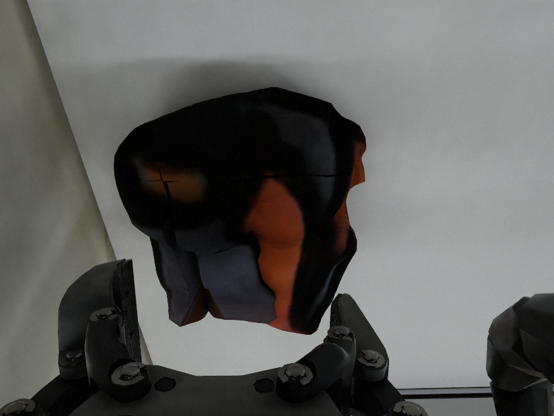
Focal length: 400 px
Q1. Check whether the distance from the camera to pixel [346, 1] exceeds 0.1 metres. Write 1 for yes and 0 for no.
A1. 1

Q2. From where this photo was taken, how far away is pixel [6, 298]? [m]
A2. 0.197 metres

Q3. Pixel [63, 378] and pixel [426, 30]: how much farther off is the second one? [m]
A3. 0.091 metres

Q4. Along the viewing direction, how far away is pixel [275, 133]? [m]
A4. 0.189 metres

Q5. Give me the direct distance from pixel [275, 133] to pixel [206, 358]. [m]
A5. 0.269 metres

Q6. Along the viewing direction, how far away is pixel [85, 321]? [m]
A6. 0.132 metres

